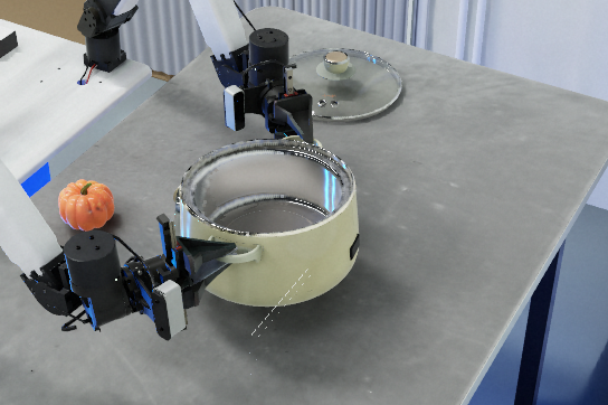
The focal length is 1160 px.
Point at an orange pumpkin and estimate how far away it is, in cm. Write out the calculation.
Pixel: (91, 209)
Opposite edges: (58, 205), (113, 205)
Apparent span = 113 − 58 = 55 px
Actual span ≈ 8.1 cm
Depth = focal length × actual span / apparent span = 1160 × 8.1 / 55 = 170.8 cm
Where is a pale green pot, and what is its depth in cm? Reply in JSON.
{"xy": [277, 223], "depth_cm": 164.7}
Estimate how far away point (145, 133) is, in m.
1.96
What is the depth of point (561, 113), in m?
2.03
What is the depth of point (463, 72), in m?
2.13
